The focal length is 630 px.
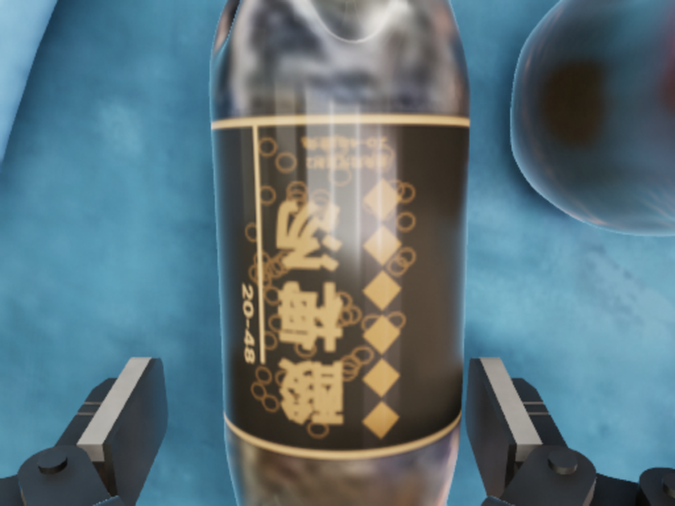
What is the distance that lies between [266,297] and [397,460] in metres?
0.04

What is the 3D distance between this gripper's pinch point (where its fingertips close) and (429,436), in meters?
0.04

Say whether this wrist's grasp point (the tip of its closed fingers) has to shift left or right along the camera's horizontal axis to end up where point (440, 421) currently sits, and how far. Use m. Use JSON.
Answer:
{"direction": "right", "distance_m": 0.028}

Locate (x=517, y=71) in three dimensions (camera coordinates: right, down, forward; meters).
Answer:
(0.044, -0.044, 0.153)

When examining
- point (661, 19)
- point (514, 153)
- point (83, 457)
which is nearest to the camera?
point (661, 19)

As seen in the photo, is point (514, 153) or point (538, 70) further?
point (514, 153)

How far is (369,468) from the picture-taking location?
0.425ft

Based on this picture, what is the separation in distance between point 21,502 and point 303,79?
0.304ft

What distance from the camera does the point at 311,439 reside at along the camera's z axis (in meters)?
0.13

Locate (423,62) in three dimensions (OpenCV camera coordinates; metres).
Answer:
(0.017, -0.037, 0.121)

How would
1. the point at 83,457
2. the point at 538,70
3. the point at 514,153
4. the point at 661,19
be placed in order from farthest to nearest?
1. the point at 514,153
2. the point at 538,70
3. the point at 83,457
4. the point at 661,19

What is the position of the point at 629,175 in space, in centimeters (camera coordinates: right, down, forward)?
(5.4, -1.4, 11.6)

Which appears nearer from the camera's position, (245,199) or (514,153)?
(245,199)

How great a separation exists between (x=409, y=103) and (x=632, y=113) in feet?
0.13

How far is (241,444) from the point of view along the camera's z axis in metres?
0.14

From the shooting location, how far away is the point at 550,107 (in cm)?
13.5

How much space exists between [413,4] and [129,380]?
0.10m

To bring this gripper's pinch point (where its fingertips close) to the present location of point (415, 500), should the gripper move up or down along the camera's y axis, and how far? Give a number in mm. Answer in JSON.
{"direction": "down", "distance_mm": 20}

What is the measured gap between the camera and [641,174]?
0.362 ft

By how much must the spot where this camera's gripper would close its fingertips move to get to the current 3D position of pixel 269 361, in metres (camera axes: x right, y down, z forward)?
(-0.009, -0.011, -0.034)

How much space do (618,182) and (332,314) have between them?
6.1 cm

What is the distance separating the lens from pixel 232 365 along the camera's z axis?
0.14m

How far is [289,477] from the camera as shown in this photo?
0.13 metres

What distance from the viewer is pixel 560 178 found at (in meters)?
0.14

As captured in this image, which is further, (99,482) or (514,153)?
(514,153)

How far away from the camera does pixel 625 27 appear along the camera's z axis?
0.360 feet
